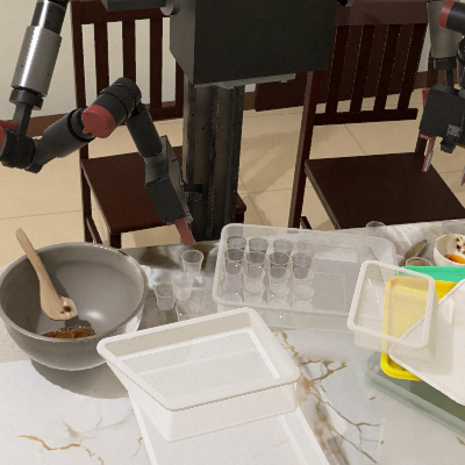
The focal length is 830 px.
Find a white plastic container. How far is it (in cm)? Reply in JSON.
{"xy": [173, 391], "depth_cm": 131.7}
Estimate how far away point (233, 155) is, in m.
2.07
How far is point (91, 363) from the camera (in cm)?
137.4
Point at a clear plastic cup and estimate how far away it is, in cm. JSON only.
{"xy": [185, 283], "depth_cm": 161.4}
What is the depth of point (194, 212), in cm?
216.8
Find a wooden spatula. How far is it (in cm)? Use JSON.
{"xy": [50, 300], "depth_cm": 145.9}
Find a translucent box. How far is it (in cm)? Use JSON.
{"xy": [380, 314], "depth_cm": 143.8}
